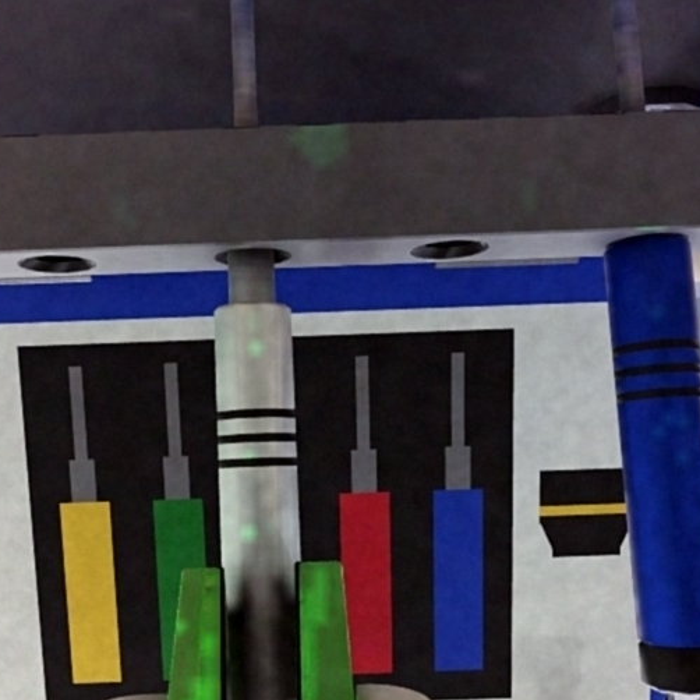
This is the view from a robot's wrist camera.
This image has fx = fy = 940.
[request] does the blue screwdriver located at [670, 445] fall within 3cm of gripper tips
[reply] No
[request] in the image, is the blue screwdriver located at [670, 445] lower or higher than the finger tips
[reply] Higher
